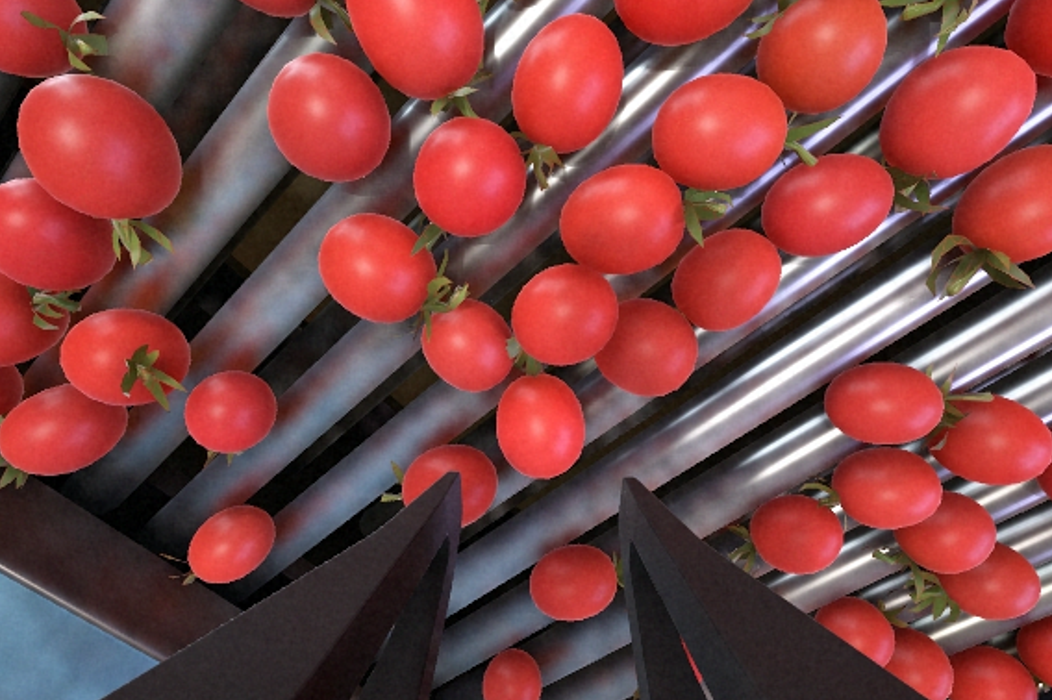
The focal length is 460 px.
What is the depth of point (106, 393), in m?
0.124
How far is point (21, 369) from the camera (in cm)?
17.8
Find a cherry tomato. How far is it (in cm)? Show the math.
Location: (539, 437)
Edge pixels: (496, 416), (582, 416)
Apparent size = 582 - 496 = 86 px
True size ~ 2.5 cm
Distance = focal length * true size / apparent size = 460 * 2.5 / 86 = 13.4 cm
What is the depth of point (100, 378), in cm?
12.1
